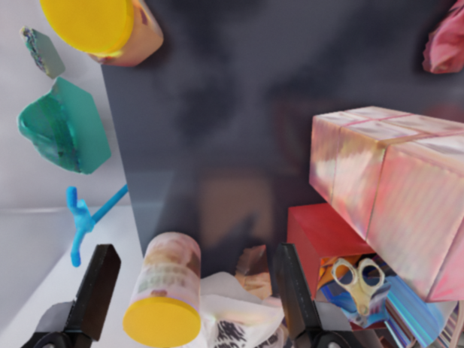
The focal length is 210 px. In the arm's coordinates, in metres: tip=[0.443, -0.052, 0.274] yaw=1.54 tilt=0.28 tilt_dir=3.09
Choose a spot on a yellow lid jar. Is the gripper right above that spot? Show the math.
Yellow lid jar: pixel (141, 45)
Spot straight below the gripper: (200, 139)
Error right in the image ≈ -0.052 m
Error up in the image ≈ 0.106 m
Image right, in the arm's axes = (cos(yaw), sin(yaw)) = (cos(1.54), sin(1.54)) = (0.031, 1.000)
Image up, in the arm's axes = (-sin(yaw), cos(yaw)) = (-1.000, 0.031)
Move = error right × image right + error up × image up = -0.052 × (0.031, 1.000) + 0.106 × (-1.000, 0.031) = (-0.108, -0.049) m
Goal = tip + move = (0.443, -0.052) + (-0.108, -0.049) = (0.335, -0.101) m
Length of the move = √((-0.108)² + (-0.049)²) = 0.119 m
Lined up (within 0.02 m)? 0.119 ≥ 0.02, so no
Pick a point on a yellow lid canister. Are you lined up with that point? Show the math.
Yellow lid canister: pixel (160, 275)
Spot straight below the gripper: (200, 139)
Error right in the image ≈ -0.055 m
Error up in the image ≈ -0.164 m
Image right, in the arm's axes = (cos(yaw), sin(yaw)) = (cos(1.54), sin(1.54)) = (0.031, 1.000)
Image up, in the arm's axes = (-sin(yaw), cos(yaw)) = (-1.000, 0.031)
Move = error right × image right + error up × image up = -0.055 × (0.031, 1.000) + (-0.164) × (-1.000, 0.031) = (0.162, -0.060) m
Goal = tip + move = (0.443, -0.052) + (0.162, -0.060) = (0.605, -0.112) m
Length of the move = √(0.162² + (-0.060)²) = 0.173 m
Lined up (within 0.02 m)? 0.173 ≥ 0.02, so no
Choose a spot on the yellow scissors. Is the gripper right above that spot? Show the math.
Yellow scissors: pixel (364, 294)
Spot straight below the gripper: (200, 139)
Error right in the image ≈ 0.198 m
Error up in the image ≈ -0.155 m
Image right, in the arm's axes = (cos(yaw), sin(yaw)) = (cos(1.54), sin(1.54)) = (0.031, 1.000)
Image up, in the arm's axes = (-sin(yaw), cos(yaw)) = (-1.000, 0.031)
Move = error right × image right + error up × image up = 0.198 × (0.031, 1.000) + (-0.155) × (-1.000, 0.031) = (0.161, 0.193) m
Goal = tip + move = (0.443, -0.052) + (0.161, 0.193) = (0.604, 0.141) m
Length of the move = √(0.161² + 0.193²) = 0.251 m
Lined up (within 0.02 m)? 0.251 ≥ 0.02, so no
